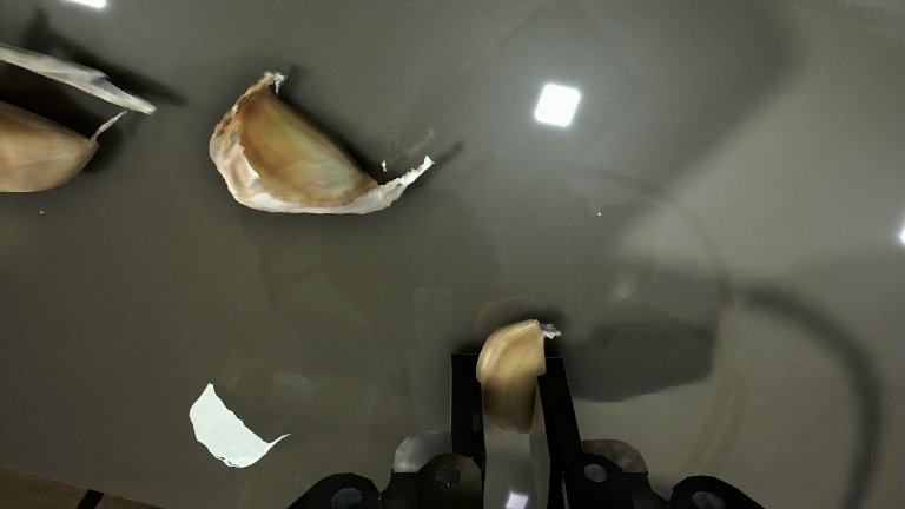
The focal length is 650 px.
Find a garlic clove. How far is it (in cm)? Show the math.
Position in the image: (522, 345)
Edges: (494, 426), (528, 319)
Size in the image = sqrt((528 - 494)^2 + (426 - 319)^2) = 112 px
Physical size: about 2.8 cm
Distance = focal length * physical size / size in the image = 650 * 2.8 / 112 = 16.2 cm
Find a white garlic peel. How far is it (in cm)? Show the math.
Position in the image: (219, 424)
Edges: (192, 407), (264, 453)
Size in the image = sqrt((264 - 192)^2 + (453 - 407)^2) = 85 px
Physical size: about 2.3 cm
Distance = focal length * physical size / size in the image = 650 * 2.3 / 85 = 17.6 cm
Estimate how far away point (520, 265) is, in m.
0.15
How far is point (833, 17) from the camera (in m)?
0.13
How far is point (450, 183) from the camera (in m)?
0.14
